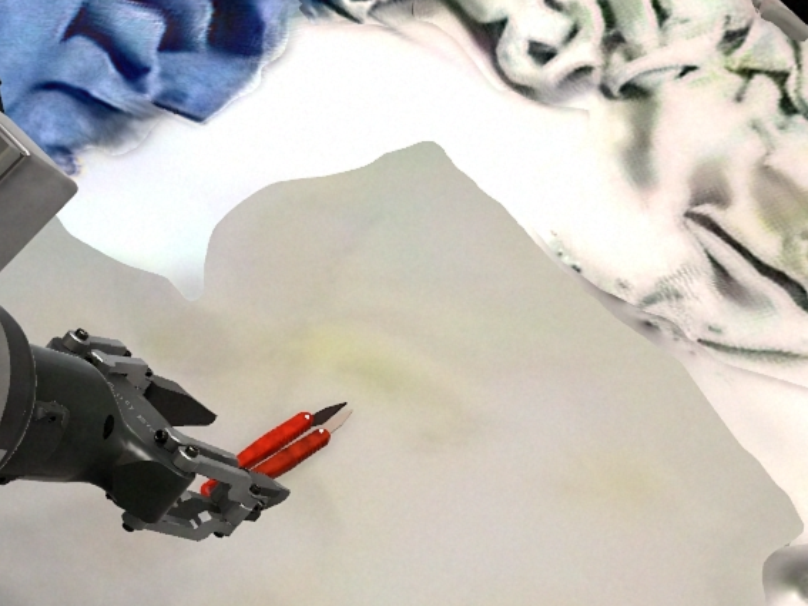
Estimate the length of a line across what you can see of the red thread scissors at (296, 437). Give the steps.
True size ≈ 2.7 cm
Opposite edges: (285, 422), (309, 456)
Size in pixels = sqrt((309 - 285)^2 + (456 - 422)^2) = 42 px
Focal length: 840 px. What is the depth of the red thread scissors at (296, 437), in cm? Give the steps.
Depth = focal length * true size / size in pixels = 840 * 2.7 / 42 = 54.0 cm
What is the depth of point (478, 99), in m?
0.94
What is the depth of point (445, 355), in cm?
60.0
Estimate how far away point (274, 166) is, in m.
0.77
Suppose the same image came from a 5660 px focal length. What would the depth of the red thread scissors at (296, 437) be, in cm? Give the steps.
Depth = focal length * true size / size in pixels = 5660 * 2.7 / 42 = 363.9 cm
